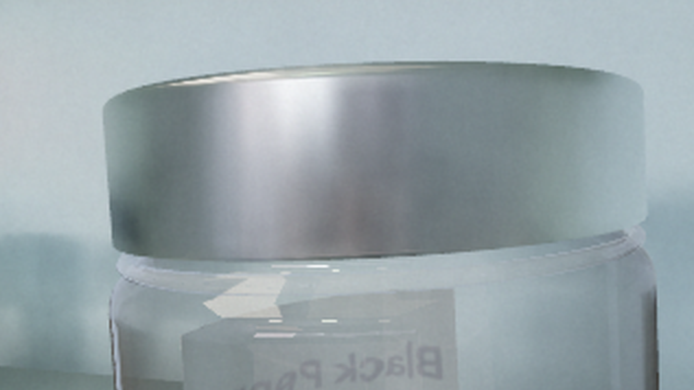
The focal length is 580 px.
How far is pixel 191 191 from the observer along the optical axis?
61 millimetres

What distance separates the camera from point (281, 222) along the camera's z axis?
0.187 feet

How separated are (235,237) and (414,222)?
0.058ft

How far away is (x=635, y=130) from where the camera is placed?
0.067 metres

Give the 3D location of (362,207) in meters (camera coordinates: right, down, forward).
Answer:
(0.002, 0.001, 0.055)

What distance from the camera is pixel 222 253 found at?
0.060 metres

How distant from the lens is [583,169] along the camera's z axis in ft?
0.194

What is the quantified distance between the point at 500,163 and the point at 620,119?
0.76 inches

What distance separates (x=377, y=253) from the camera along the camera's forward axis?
0.055 m

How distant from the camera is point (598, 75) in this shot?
0.198 ft

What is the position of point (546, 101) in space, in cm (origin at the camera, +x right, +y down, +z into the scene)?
(2.0, -1.0, 5.7)

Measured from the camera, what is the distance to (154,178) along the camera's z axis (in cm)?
6.5

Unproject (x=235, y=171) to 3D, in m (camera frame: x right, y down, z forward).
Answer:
(-0.010, -0.002, 0.059)

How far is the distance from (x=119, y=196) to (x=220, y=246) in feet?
0.061

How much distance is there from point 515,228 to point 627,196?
1.9 cm

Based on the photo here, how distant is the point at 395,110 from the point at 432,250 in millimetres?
14

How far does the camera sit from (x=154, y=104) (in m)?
0.064
